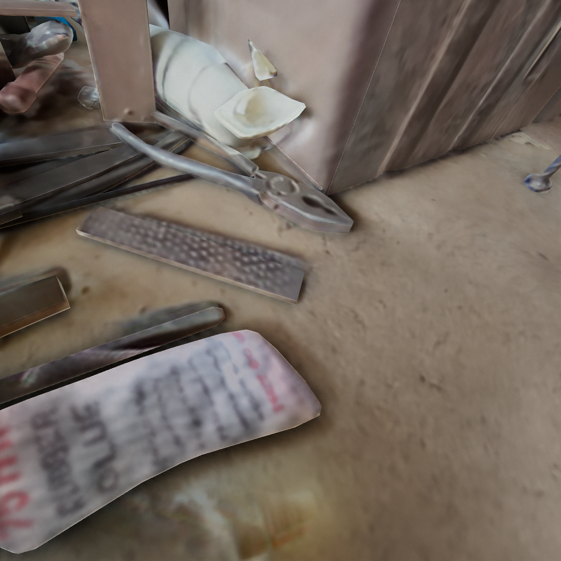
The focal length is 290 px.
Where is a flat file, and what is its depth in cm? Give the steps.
Location: (258, 268)
Edges: (86, 219), (300, 288)
Size in pixels = sqrt((300 - 86)**2 + (288 - 219)**2) = 225 px
Real size ~ 15.3 cm
Depth = focal length * real size / size in pixels = 290 * 15.3 / 225 = 19.7 cm
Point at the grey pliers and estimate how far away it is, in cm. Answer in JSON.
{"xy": [333, 219], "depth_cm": 23.6}
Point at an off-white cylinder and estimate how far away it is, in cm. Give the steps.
Location: (213, 84)
Edges: (191, 122), (228, 64)
Size in pixels = sqrt((228 - 191)**2 + (122 - 64)**2) = 69 px
Real size ~ 6.2 cm
Depth = focal length * real size / size in pixels = 290 * 6.2 / 69 = 26.1 cm
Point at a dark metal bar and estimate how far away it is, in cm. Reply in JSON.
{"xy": [22, 378], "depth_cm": 12.6}
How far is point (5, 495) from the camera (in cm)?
9.6
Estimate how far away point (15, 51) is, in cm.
28.4
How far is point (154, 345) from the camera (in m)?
0.150
